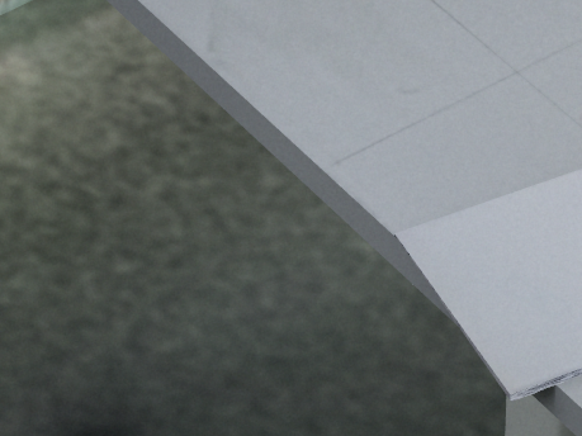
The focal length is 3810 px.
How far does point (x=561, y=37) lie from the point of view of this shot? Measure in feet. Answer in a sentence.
Point (x=561, y=37) has a depth from the camera of 5.7 feet.
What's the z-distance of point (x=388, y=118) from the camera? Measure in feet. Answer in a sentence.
Point (x=388, y=118) is at a depth of 5.5 feet.
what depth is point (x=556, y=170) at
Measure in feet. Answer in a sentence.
In this image, the depth of point (x=556, y=170) is roughly 5.5 feet.
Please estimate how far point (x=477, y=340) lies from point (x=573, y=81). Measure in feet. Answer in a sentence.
The vector from point (x=477, y=340) to point (x=573, y=81) has a length of 0.6 feet.
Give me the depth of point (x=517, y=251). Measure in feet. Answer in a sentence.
The range from the camera to point (x=517, y=251) is 5.3 feet.
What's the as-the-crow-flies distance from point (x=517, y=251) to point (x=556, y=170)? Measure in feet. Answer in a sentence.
The segment joining point (x=517, y=251) and point (x=556, y=170) has a length of 0.2 feet.
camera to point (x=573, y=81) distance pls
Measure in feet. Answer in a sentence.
The camera sees point (x=573, y=81) at a depth of 5.6 feet.
